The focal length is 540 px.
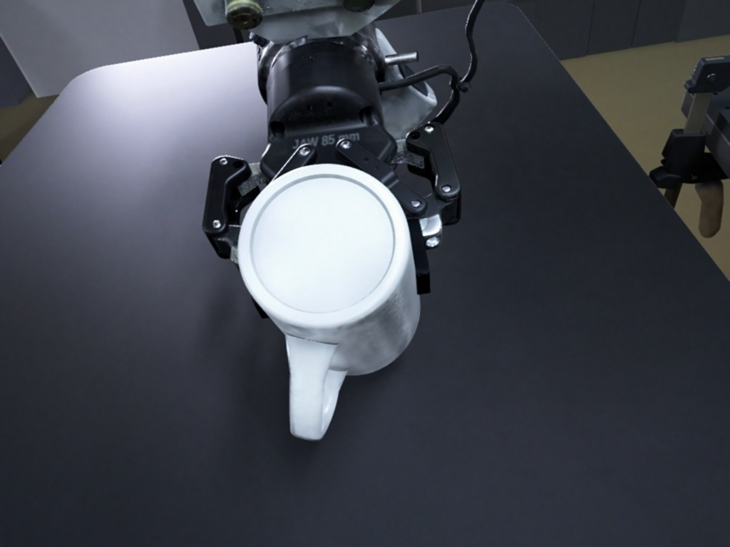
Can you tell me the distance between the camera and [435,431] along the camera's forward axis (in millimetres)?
316

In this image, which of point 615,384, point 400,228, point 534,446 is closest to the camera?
point 400,228

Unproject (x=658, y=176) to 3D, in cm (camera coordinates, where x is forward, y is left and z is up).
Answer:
(58.0, -31.7, 10.5)

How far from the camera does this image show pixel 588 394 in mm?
319

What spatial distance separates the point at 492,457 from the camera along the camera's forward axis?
300 millimetres

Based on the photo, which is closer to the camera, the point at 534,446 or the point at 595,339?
the point at 534,446

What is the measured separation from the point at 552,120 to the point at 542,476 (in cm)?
38.3

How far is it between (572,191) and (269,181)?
0.888ft

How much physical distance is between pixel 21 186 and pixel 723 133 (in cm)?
74.1

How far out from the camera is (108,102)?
0.747 metres

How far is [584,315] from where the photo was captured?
0.362 metres

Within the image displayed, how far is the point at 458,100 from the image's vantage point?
1.301ft

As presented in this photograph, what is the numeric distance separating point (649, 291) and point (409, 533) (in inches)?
9.09

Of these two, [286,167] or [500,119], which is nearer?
[286,167]

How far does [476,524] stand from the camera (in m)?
0.276

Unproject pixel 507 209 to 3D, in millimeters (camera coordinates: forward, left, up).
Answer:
(455, -121, 55)

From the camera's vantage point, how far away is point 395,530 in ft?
0.917
